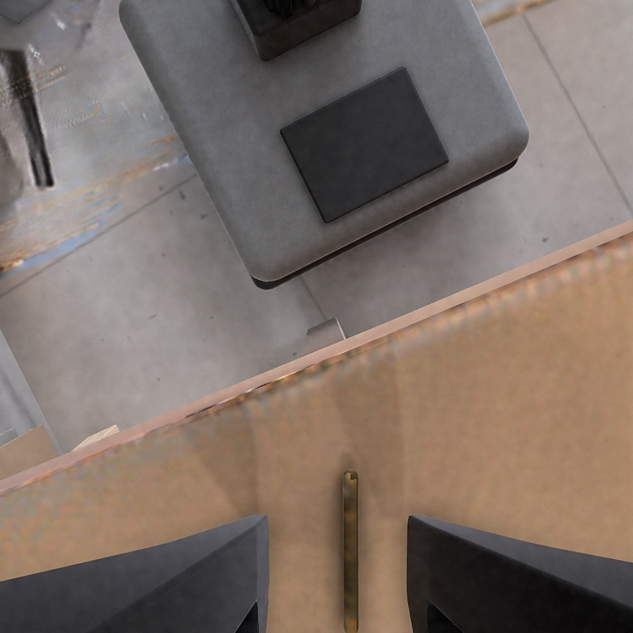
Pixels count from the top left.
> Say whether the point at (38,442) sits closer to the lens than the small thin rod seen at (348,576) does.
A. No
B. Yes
A
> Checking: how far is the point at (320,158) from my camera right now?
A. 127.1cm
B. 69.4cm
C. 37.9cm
B
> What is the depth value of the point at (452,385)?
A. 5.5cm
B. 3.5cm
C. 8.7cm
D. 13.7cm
C
